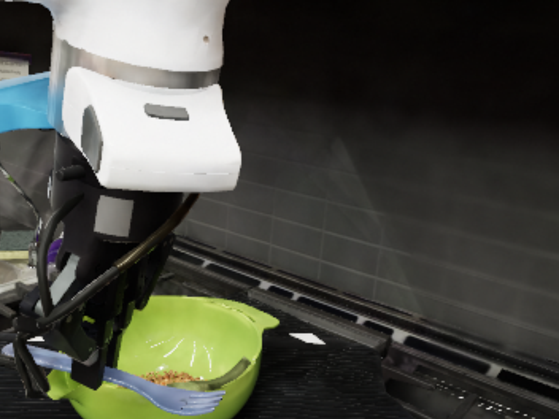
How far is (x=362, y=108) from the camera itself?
32.57 inches

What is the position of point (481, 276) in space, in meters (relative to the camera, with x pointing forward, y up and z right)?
(0.764, -0.087, 0.260)

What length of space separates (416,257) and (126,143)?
2.063 ft

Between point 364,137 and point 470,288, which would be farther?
point 364,137

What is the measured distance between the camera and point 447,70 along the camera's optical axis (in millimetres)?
749

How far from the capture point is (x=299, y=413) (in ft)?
1.92

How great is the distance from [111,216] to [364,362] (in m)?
0.46

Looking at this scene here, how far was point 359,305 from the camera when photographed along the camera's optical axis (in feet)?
2.75

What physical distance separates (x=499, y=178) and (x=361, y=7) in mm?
292

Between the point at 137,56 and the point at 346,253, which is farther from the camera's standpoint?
the point at 346,253

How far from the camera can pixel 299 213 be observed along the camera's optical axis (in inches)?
36.32

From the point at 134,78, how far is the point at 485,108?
1.828 feet

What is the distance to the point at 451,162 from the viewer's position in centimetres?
76.4

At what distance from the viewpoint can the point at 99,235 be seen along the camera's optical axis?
31.6 cm

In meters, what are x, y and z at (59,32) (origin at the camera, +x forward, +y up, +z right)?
(0.281, 0.084, -0.105)

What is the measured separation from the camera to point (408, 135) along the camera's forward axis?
2.602 feet

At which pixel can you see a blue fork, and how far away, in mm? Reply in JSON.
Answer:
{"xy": [191, 403], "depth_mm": 386}

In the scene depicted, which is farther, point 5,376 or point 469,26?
point 469,26
